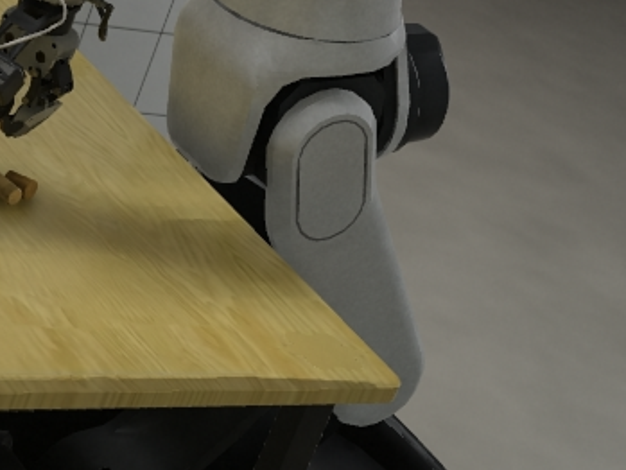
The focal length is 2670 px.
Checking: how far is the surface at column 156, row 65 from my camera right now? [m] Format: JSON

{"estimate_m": 3.57}

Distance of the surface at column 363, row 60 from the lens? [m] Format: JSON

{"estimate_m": 2.93}

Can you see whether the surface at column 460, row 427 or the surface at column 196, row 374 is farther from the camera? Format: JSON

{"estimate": "surface at column 460, row 427"}

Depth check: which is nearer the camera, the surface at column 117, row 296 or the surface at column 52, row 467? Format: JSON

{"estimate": "surface at column 117, row 296"}

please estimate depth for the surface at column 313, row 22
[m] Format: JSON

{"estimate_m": 2.89}

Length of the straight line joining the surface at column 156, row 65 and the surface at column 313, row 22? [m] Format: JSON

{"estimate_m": 0.72}

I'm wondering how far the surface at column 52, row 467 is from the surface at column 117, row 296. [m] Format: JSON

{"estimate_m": 0.78}

